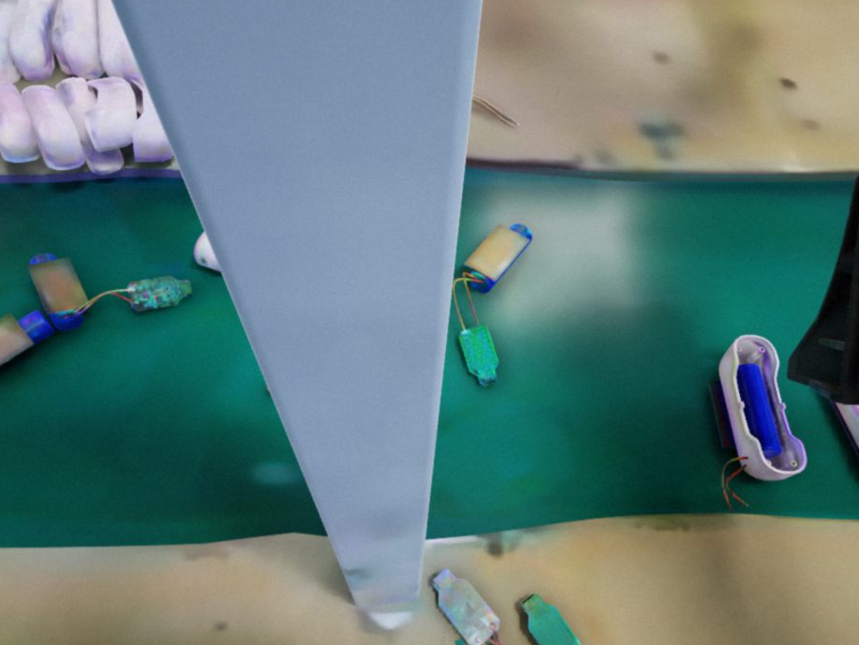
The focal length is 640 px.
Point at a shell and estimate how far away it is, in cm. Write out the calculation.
Location: (758, 356)
Opposite edges: (738, 337), (779, 480)
Size in pixels = sqrt((779 - 738)**2 + (480 - 337)**2) = 149 px
Actual size ~ 9.4 cm
Depth = focal length * actual size / size in pixels = 640 * 9.4 / 149 = 40.4 cm
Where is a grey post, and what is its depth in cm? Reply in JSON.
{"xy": [266, 115], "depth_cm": 6.9}
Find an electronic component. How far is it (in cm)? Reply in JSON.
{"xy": [554, 636], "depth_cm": 33.5}
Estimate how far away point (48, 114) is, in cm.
45.9
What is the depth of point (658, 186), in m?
0.52
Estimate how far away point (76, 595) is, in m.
0.35
